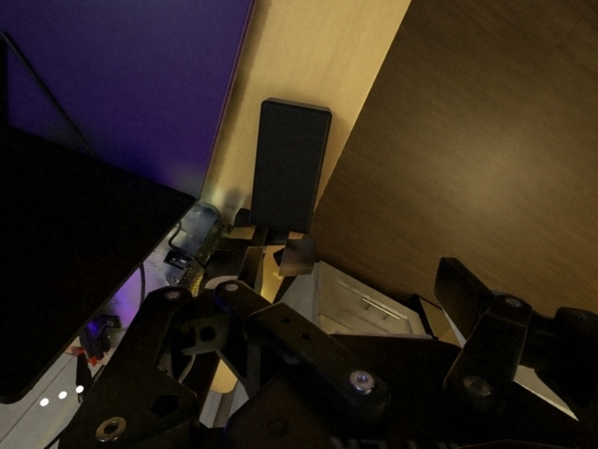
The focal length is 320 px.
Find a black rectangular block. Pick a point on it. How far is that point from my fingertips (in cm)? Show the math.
Where the fingertips would meet: pixel (346, 257), depth ≈ 17.2 cm
Black rectangular block: pixel (292, 149), depth ≈ 34.8 cm
Forward = object depth - fingertip depth = 34.8 - 17.2 = 17.6 cm
Right of the fingertips ≈ -3.2 cm
Down from the fingertips ≈ -9.9 cm
Distance = √(forward² + right² + down²) = √(17.6² + (-3.2)² + (-9.9)²) = 20.4 cm
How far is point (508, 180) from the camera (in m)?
1.13
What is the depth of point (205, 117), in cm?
36.4
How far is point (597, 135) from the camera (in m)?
1.05
